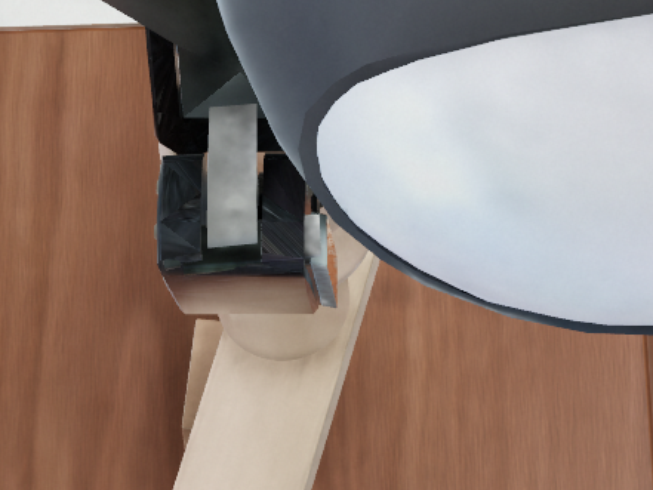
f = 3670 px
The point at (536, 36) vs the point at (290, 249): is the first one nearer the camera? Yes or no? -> Yes.
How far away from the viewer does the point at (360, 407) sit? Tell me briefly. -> The point at (360, 407) sits 0.899 metres from the camera.
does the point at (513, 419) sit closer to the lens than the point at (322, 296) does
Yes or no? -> No.
